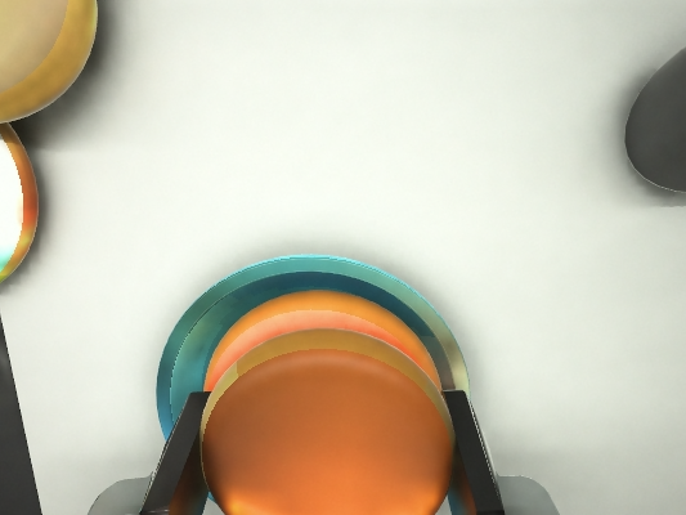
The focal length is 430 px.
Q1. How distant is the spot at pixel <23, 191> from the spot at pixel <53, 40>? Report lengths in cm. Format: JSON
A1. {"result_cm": 4.5}

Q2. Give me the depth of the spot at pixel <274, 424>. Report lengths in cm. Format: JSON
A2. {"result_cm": 10.3}

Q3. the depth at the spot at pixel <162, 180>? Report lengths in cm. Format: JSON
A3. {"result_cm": 13.2}

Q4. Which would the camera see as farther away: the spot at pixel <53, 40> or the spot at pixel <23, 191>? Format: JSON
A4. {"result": "spot at pixel <23, 191>"}

